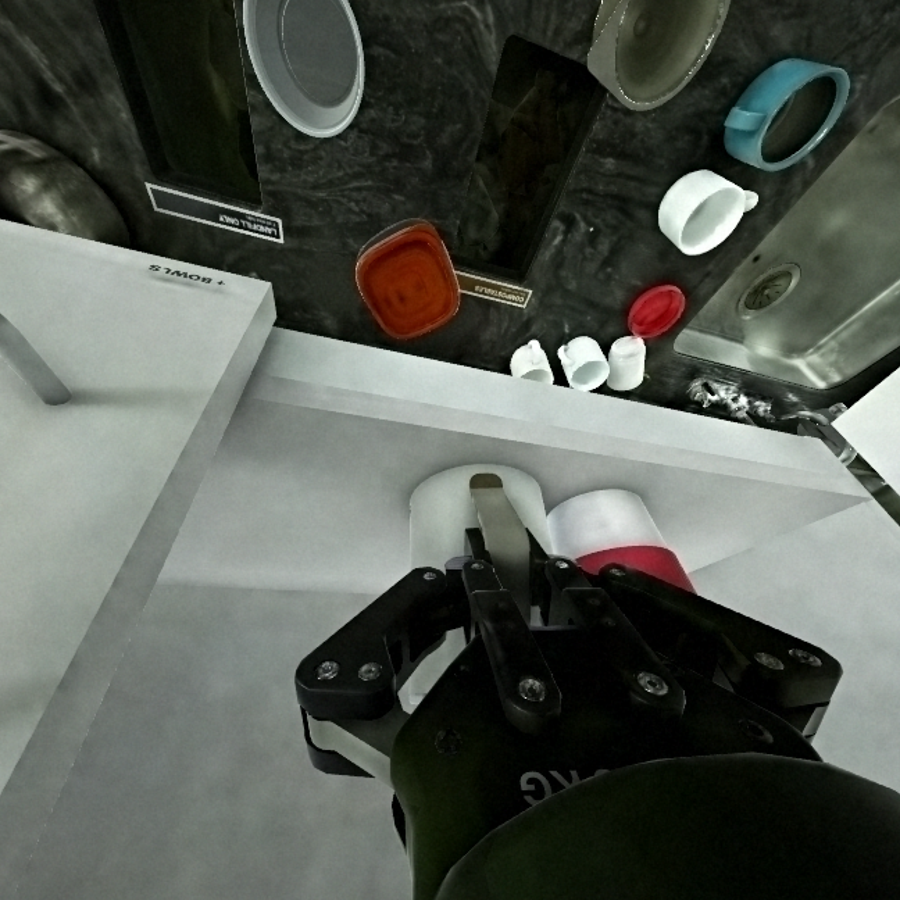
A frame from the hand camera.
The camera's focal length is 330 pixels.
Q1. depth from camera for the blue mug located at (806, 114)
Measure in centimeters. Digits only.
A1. 41.1

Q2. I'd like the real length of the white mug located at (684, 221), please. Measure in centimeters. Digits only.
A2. 10.9

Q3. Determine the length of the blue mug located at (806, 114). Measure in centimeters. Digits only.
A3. 11.3

